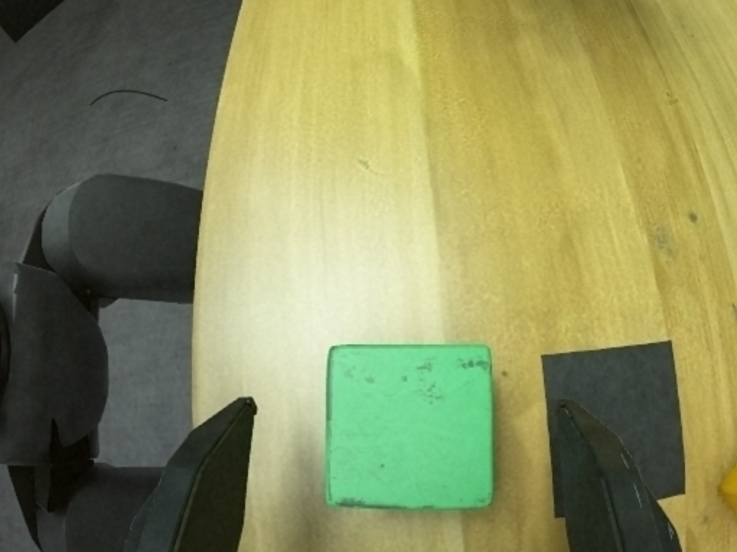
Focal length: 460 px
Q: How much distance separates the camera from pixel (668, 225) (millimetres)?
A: ~148 millimeters
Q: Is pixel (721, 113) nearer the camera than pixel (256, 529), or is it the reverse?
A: pixel (256, 529)
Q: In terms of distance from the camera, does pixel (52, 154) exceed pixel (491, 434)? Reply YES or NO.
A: YES
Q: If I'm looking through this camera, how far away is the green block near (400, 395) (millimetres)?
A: ~104 millimeters
